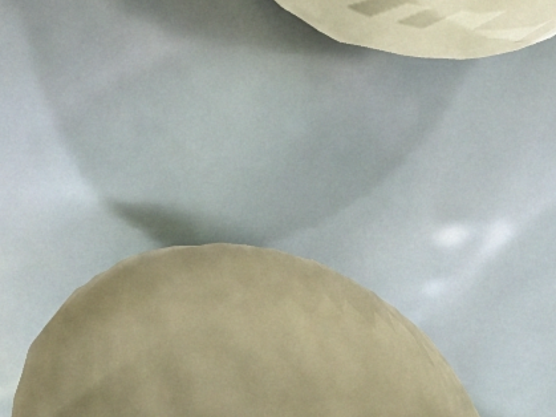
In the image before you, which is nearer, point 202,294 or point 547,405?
point 202,294

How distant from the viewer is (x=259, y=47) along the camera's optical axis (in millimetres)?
118

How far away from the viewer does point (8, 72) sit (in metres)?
0.111

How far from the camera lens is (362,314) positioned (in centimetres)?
9.9

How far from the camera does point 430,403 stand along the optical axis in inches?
3.78

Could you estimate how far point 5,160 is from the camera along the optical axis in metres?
0.119

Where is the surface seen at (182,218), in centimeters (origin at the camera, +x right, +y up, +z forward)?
(-1.4, -0.2, 13.3)

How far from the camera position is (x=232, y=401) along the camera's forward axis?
0.082 metres

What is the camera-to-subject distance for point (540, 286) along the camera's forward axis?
16.2 cm

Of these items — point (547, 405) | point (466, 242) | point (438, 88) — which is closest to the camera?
point (438, 88)

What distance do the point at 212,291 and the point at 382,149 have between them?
0.172 ft

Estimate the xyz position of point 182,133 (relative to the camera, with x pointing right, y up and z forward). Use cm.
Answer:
(-1.3, 1.0, 12.3)

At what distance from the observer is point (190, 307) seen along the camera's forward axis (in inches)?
3.45

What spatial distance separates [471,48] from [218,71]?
42 millimetres

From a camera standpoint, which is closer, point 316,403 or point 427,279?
point 316,403

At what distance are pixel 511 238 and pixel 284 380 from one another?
0.079m

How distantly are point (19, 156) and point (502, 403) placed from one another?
114 millimetres

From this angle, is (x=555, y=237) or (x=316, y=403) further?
(x=555, y=237)

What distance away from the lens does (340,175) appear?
0.135 metres

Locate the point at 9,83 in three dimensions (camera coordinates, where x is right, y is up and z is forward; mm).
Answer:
(-34, 16, 112)

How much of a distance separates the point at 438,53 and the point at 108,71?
46 mm

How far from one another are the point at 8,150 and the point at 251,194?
0.036 metres

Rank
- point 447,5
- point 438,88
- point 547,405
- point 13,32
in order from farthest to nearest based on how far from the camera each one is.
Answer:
point 547,405 > point 438,88 > point 13,32 > point 447,5
